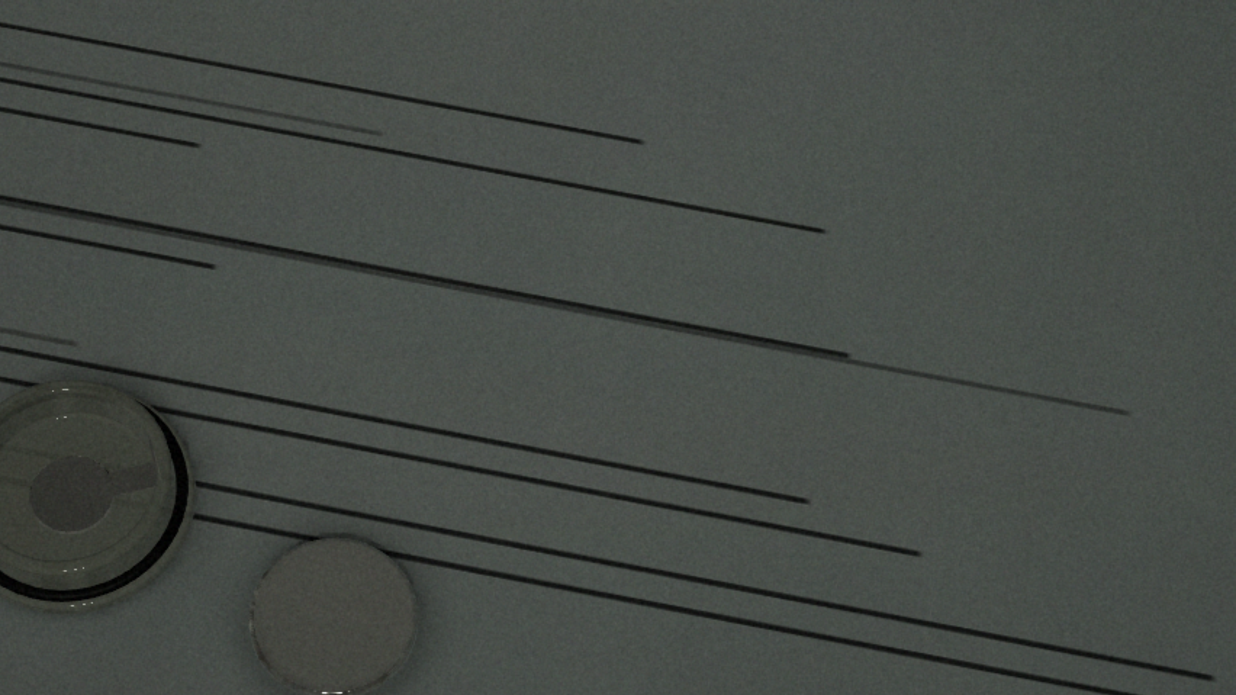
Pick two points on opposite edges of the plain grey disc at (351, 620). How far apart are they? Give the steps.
True span ~ 2.0 cm
Opposite edges: (249, 620), (417, 620)
Apparent span = 417 - 249 = 168 px
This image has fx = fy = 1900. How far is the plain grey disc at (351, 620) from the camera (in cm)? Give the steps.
Depth = focal length * true span / apparent span = 1900 * 2.0 / 168 = 22.6 cm
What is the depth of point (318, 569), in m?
0.23
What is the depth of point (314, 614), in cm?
22.5
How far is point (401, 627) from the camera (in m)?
0.23
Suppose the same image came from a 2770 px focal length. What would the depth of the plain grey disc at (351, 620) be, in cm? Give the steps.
Depth = focal length * true span / apparent span = 2770 * 2.0 / 168 = 33.0 cm
